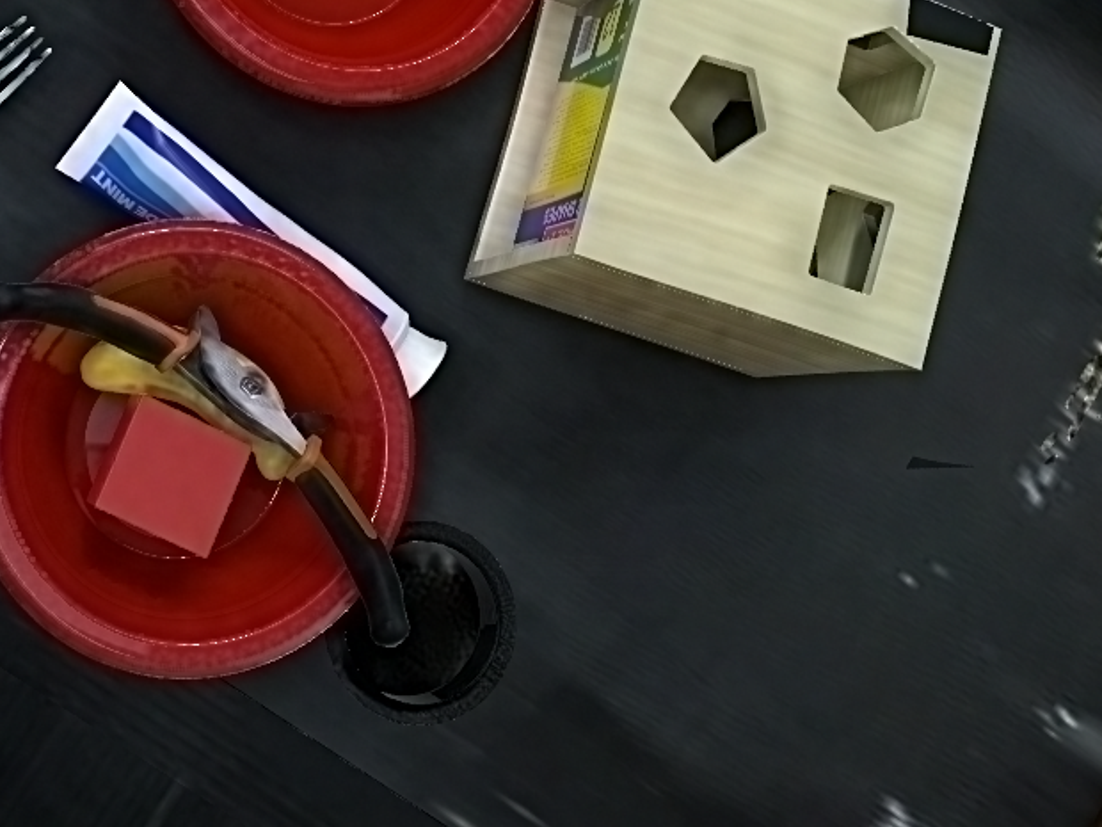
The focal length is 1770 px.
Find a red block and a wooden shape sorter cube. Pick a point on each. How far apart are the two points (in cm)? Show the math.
Red block: at (194, 477), depth ≈ 68.3 cm
Wooden shape sorter cube: at (710, 6), depth ≈ 65.3 cm
Gap in the image plane ≈ 26.2 cm
Depth gap = 68.3 - 65.3 = 3.0 cm
Distance = sqrt(gap in the image plane^2 + depth gap^2) = sqrt(26.2^2 + 3.0^2) = 26.4 cm
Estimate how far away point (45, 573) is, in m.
0.663
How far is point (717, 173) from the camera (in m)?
0.647
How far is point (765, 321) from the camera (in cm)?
65.7
